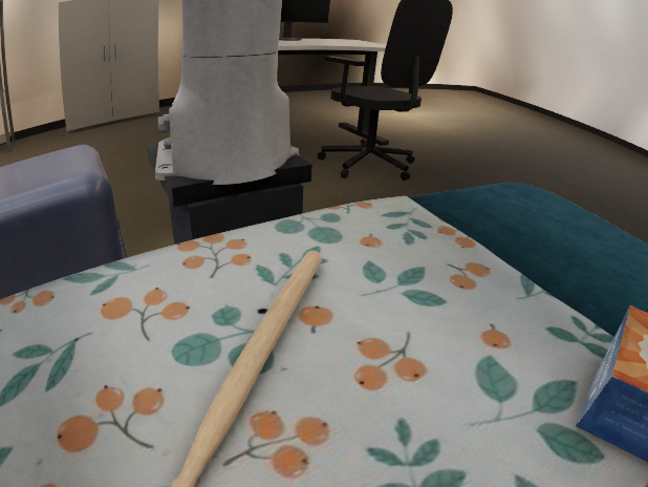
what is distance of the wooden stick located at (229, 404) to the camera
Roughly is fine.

~0.24 metres.

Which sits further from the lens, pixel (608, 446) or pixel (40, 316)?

Pixel (40, 316).

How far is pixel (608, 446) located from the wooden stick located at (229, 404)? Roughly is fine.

~0.23 metres.

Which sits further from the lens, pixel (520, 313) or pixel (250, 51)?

Pixel (250, 51).

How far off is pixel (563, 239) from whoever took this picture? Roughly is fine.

~0.48 metres.

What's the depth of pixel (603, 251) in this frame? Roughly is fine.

~0.46 metres.

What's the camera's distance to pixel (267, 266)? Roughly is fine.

~0.39 metres.

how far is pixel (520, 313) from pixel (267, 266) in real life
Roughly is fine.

~0.21 metres.

